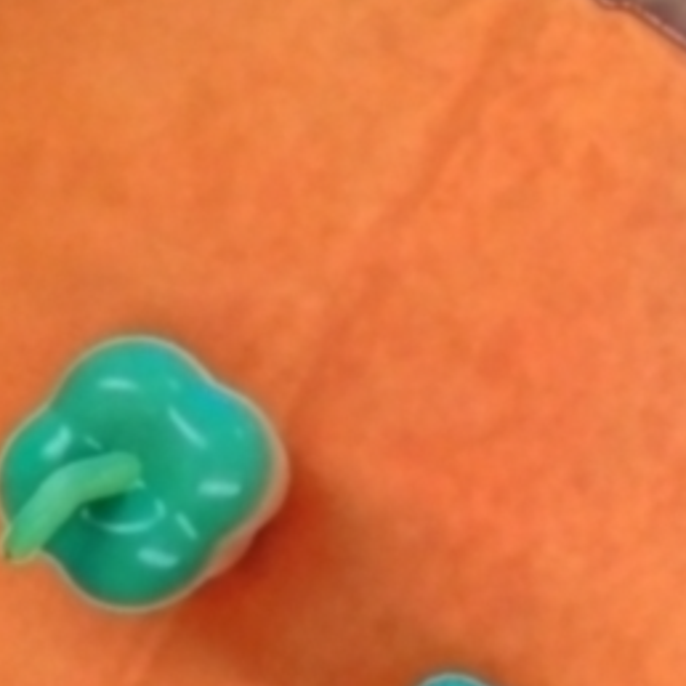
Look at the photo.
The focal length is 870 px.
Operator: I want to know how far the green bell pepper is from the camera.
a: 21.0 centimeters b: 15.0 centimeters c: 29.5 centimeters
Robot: b
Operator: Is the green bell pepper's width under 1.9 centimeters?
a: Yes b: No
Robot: b
